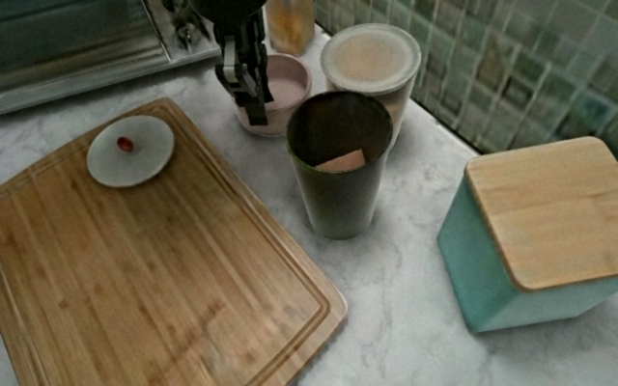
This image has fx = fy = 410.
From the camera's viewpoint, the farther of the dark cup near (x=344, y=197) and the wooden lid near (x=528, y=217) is the dark cup.
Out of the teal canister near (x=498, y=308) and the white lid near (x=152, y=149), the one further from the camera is the white lid.
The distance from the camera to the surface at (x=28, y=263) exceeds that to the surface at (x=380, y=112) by 10.0 centimeters.
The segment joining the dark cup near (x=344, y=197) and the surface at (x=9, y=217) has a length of 42.1 centimeters.
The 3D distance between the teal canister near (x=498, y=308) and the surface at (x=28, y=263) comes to 49.3 centimeters.
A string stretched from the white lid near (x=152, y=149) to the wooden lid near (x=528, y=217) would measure 43.2 centimeters.
